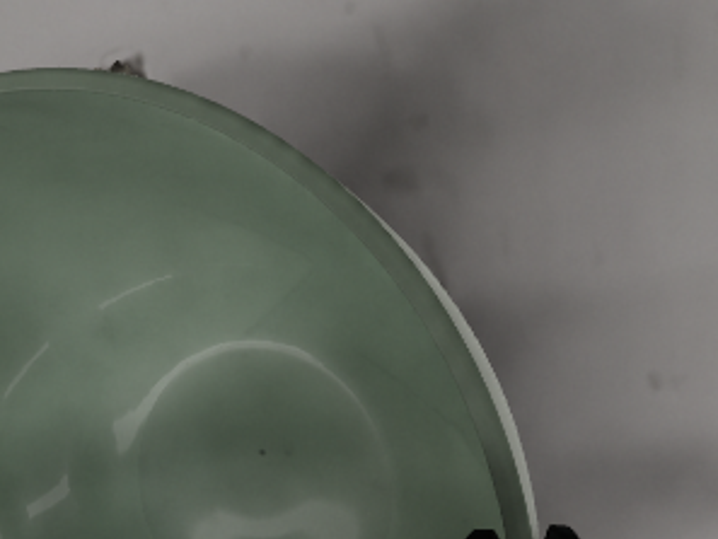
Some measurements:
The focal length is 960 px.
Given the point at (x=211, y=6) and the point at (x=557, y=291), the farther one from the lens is the point at (x=211, y=6).
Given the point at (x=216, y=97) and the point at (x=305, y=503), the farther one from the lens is the point at (x=216, y=97).
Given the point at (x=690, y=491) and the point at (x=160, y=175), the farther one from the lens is the point at (x=690, y=491).
